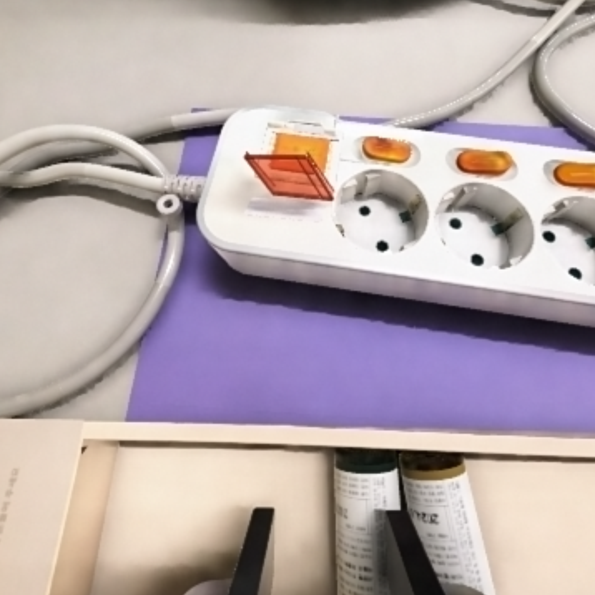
### I need to point straight at the white power strip at (524, 226). How much left/right, how much up/down?
0.082 m to the right; 0.107 m up

### How far do you have to raise or lower the gripper, in its own frame, to point straight at the point at (311, 579)?
0.028 m down

### How big is the sideways gap from the hand to the point at (311, 579), and which way?
0.007 m to the left

### Give the lateral move that would center the gripper on the point at (218, 215).
0.044 m to the left

### Determine the axial distance between the fingertips and the white power strip at (524, 226).
0.018 m

